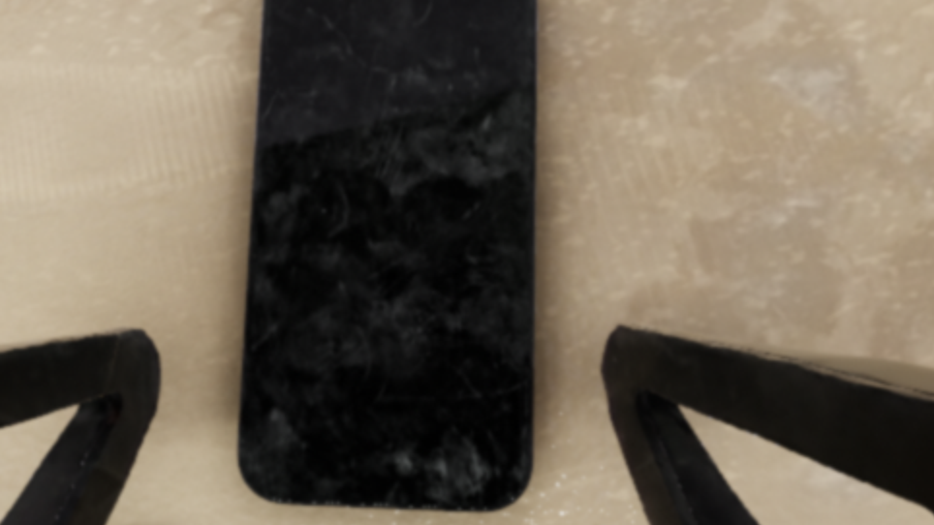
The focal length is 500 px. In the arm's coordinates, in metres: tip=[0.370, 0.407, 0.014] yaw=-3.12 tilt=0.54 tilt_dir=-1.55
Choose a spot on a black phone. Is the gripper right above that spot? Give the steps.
Black phone: pixel (421, 66)
Spot straight below the gripper: (384, 357)
Offset right in the picture ≈ 0.009 m
Offset up in the picture ≈ 0.074 m
Picture right, in the arm's axes = (cos(yaw), sin(yaw)) = (cos(-3.12), sin(-3.12)) = (-1.000, -0.022)
Picture up, in the arm's axes = (-sin(yaw), cos(yaw)) = (0.022, -1.000)
Move = offset right · picture right + offset up · picture up = 0.009 · (-1.000, -0.022) + 0.074 · (0.022, -1.000) = (-0.007, -0.074) m
New position = tip + move = (0.370, 0.407) + (-0.007, -0.074) = (0.363, 0.333) m
Distance to move = √((-0.007)² + (-0.074)²) = 0.074 m
Lined up (within 0.02 m)? 0.074 ≥ 0.02, so no
